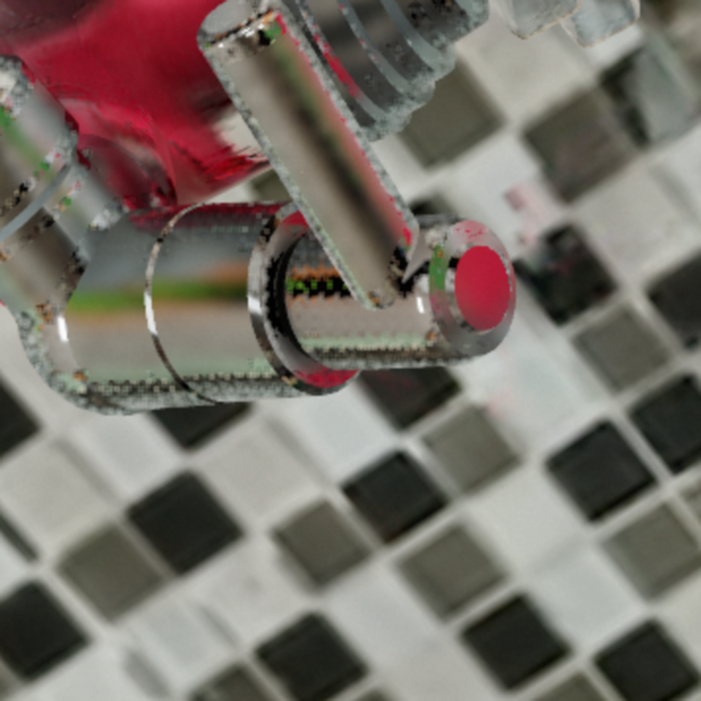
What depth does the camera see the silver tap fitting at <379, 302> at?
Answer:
17.6 inches
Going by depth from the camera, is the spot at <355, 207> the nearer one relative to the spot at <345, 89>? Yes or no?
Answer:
yes
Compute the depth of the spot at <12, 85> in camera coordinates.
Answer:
18.7 inches
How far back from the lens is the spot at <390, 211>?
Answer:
17.5 inches
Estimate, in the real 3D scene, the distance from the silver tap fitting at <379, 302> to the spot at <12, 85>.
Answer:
2.4 inches
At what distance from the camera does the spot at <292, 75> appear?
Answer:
17.0 inches
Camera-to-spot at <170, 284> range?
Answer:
18.5 inches
